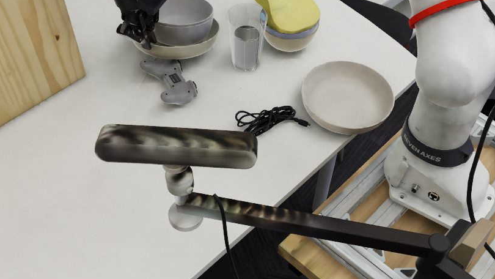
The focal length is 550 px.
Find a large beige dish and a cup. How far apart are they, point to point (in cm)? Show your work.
Large beige dish: pixel (350, 104), depth: about 131.0 cm
Cup: pixel (244, 48), depth: about 128.1 cm
Gap across the image: about 28.3 cm
Depth gap = 131.0 - 128.1 = 2.9 cm
Straight-line distance = sqrt(gap across the image^2 + depth gap^2) = sqrt(28.3^2 + 2.9^2) = 28.4 cm
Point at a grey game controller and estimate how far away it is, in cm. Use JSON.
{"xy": [170, 96], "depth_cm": 121.2}
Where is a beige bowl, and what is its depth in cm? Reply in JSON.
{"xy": [292, 46], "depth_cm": 135.7}
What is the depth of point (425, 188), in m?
1.023
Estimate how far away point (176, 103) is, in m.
1.241
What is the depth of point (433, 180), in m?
0.998
